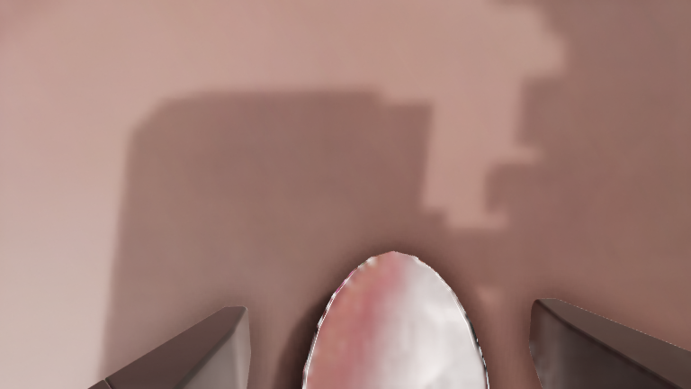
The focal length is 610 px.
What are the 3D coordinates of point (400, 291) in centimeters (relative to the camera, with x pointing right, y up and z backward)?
(1.1, -1.9, -11.6)

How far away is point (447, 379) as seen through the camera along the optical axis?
0.385 ft

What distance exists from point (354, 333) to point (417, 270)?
0.69 inches

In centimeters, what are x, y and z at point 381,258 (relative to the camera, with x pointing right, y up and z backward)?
(0.7, -1.2, -11.3)

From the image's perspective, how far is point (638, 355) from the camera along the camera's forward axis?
7.9 cm

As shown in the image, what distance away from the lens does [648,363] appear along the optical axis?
3.00 inches

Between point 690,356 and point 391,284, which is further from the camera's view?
point 391,284

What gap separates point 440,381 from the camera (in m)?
0.118

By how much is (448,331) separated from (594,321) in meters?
0.030

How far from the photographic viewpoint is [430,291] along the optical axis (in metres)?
0.115

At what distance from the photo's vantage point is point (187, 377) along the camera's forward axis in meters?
0.075

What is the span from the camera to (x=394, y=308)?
0.117 m

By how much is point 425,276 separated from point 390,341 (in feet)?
0.051

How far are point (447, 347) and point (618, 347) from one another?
0.039 meters

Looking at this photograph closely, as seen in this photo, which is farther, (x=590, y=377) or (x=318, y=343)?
(x=318, y=343)

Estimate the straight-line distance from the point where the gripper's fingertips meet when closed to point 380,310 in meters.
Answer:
0.007

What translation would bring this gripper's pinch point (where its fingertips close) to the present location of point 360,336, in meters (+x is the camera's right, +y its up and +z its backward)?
(-0.005, -0.003, -0.007)

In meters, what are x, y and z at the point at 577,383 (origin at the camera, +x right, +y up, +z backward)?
(0.035, -0.028, -0.091)

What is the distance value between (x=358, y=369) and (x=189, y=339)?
1.62 inches

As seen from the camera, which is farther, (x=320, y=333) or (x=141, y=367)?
(x=320, y=333)

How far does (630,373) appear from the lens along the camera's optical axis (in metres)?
0.077

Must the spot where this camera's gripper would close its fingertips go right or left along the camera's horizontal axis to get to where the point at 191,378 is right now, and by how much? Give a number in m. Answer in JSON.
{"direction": "left", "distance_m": 0.027}

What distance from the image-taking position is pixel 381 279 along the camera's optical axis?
0.115 m
